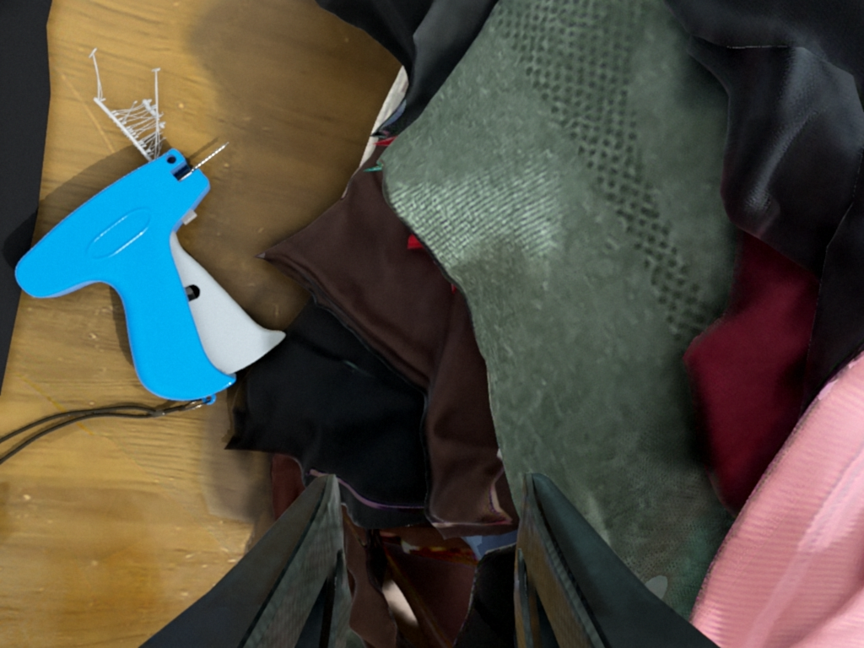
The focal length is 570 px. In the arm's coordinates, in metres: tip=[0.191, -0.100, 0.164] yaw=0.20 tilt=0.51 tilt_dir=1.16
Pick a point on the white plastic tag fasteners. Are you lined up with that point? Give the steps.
White plastic tag fasteners: at (110, 114)
Spot straight below the gripper: (304, 345)
Error right in the image ≈ -0.092 m
Error up in the image ≈ 0.126 m
Image right, in the arm's axes = (cos(yaw), sin(yaw)) = (cos(0.20), sin(0.20)) = (0.980, 0.199)
Image up, in the arm's axes = (-sin(yaw), cos(yaw)) = (-0.199, 0.980)
Move = error right × image right + error up × image up = -0.092 × (0.980, 0.199) + 0.126 × (-0.199, 0.980) = (-0.115, 0.105) m
Goal = tip + move = (0.191, -0.100) + (-0.115, 0.105) = (0.076, 0.005) m
Length of the move = √((-0.115)² + 0.105²) = 0.156 m
Lined up (within 0.02 m)? 0.156 ≥ 0.02, so no
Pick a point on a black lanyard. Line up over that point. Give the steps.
Black lanyard: at (158, 413)
Spot straight below the gripper: (304, 345)
Error right in the image ≈ -0.082 m
Error up in the image ≈ -0.036 m
Image right, in the arm's axes = (cos(yaw), sin(yaw)) = (cos(0.20), sin(0.20)) = (0.980, 0.199)
Image up, in the arm's axes = (-sin(yaw), cos(yaw)) = (-0.199, 0.980)
Move = error right × image right + error up × image up = -0.082 × (0.980, 0.199) + (-0.036) × (-0.199, 0.980) = (-0.073, -0.052) m
Goal = tip + move = (0.191, -0.100) + (-0.073, -0.052) = (0.118, -0.152) m
Length of the move = √((-0.073)² + (-0.052)²) = 0.090 m
Lined up before the move (within 0.02 m)? 0.090 ≥ 0.02, so no
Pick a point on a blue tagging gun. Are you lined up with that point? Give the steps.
Blue tagging gun: at (129, 220)
Spot straight below the gripper: (304, 345)
Error right in the image ≈ -0.087 m
Error up in the image ≈ 0.072 m
Image right, in the arm's axes = (cos(yaw), sin(yaw)) = (cos(0.20), sin(0.20)) = (0.980, 0.199)
Image up, in the arm's axes = (-sin(yaw), cos(yaw)) = (-0.199, 0.980)
Move = error right × image right + error up × image up = -0.087 × (0.980, 0.199) + 0.072 × (-0.199, 0.980) = (-0.100, 0.053) m
Goal = tip + move = (0.191, -0.100) + (-0.100, 0.053) = (0.091, -0.047) m
Length of the move = √((-0.100)² + 0.053²) = 0.113 m
Lined up (within 0.02 m)? 0.113 ≥ 0.02, so no
